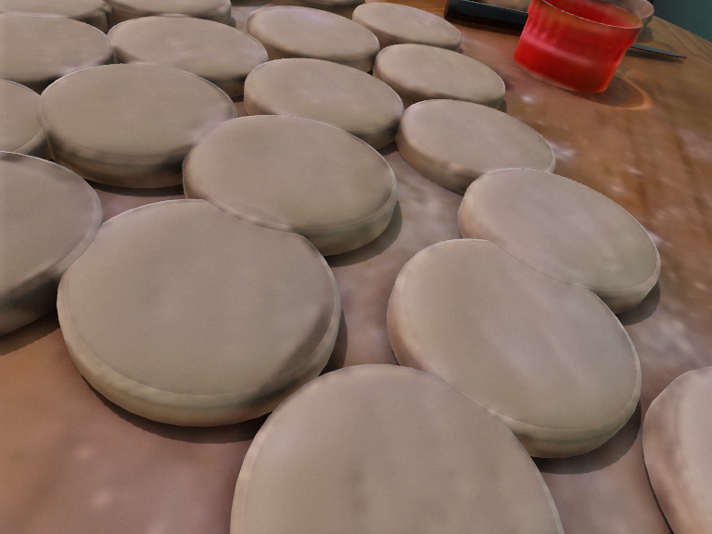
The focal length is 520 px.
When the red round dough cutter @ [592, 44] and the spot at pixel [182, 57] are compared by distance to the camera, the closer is the spot at pixel [182, 57].
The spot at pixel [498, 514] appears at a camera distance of 10.6 cm.
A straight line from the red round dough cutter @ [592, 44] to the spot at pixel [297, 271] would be 26.1 cm long.
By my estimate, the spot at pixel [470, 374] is 13.1 cm from the camera.
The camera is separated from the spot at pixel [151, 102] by 19.8 cm.
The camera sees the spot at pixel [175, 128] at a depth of 18.8 cm.
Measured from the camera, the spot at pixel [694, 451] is 12.6 cm away.
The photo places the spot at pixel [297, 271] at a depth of 14.7 cm.
